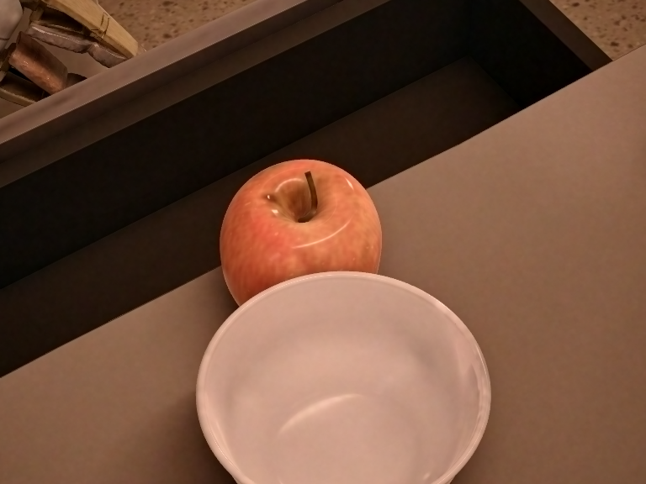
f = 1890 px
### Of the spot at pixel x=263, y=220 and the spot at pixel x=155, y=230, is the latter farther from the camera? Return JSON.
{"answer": true}

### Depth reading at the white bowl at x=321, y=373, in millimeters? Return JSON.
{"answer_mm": 895}

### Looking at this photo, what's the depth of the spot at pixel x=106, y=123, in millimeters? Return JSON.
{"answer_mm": 1214}

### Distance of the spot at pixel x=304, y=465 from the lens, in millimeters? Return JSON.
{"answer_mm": 877}

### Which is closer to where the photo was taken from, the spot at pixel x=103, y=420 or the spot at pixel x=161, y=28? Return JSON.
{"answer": "spot at pixel x=103, y=420"}

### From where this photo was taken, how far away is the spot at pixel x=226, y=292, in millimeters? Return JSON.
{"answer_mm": 952}

